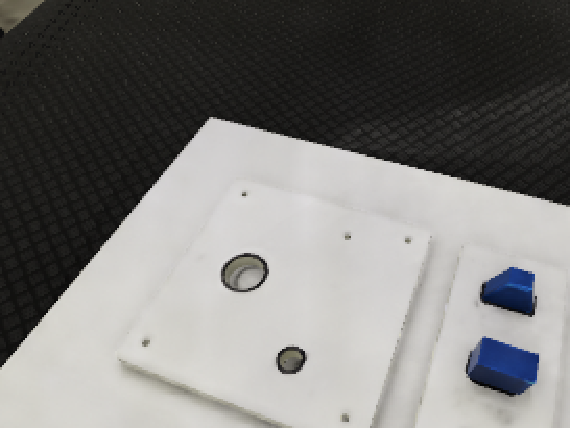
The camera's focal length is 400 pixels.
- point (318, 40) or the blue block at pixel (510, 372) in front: The blue block at pixel (510, 372)
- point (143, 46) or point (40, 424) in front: Point (40, 424)
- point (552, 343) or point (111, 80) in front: Point (552, 343)
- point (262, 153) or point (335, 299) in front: Point (335, 299)
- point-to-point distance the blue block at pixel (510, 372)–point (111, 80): 12.9 in
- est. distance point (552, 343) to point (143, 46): 14.0 in
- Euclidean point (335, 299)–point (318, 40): 9.6 in
